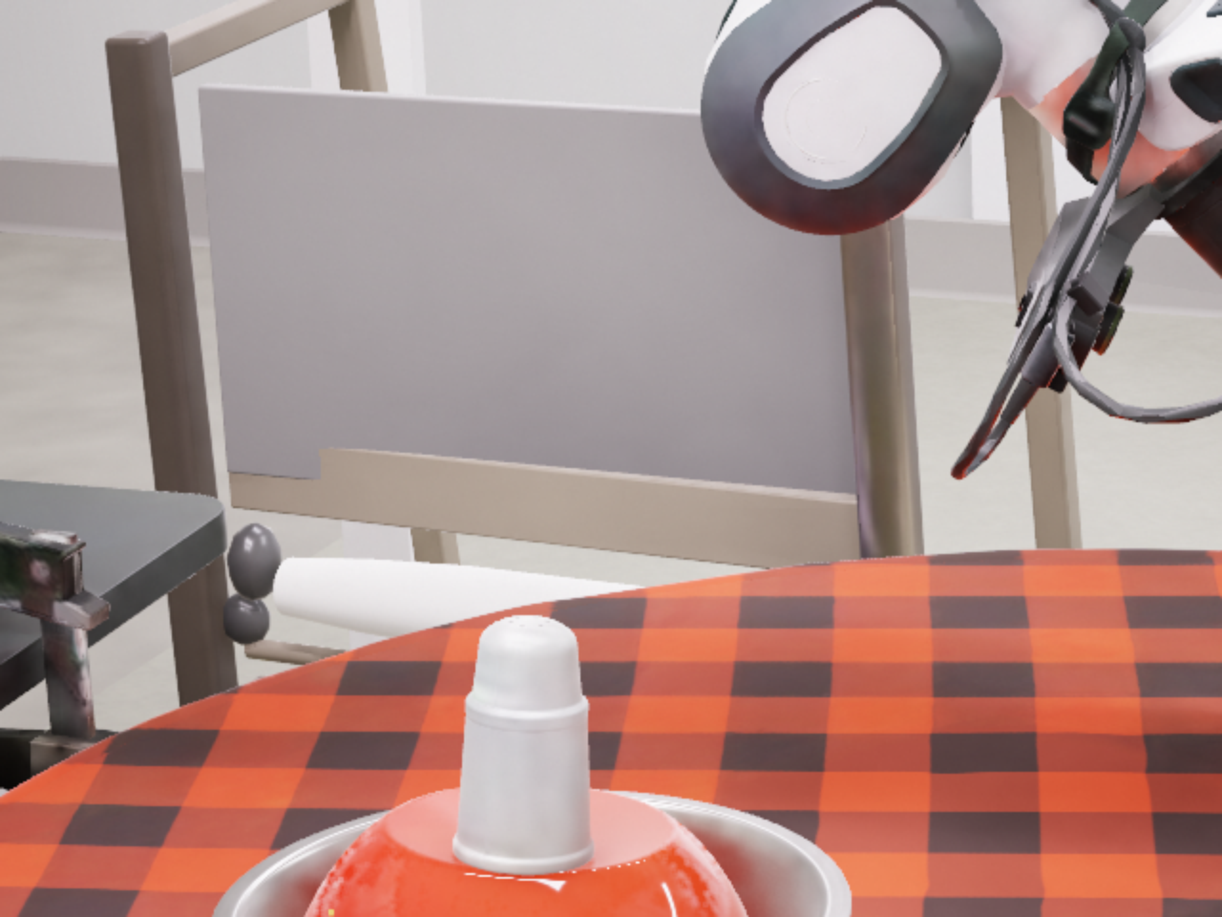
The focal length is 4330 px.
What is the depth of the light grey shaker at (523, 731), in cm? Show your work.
Physical span ≈ 7.7 cm
Opposite edges: (523, 615), (523, 874)
Apparent span = 874 - 615 = 259 px
Depth = focal length · physical span / apparent span = 4330 · 7.7 / 259 = 128.7 cm
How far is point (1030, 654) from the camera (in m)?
1.752
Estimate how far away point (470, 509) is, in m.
2.723
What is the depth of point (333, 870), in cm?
133.6
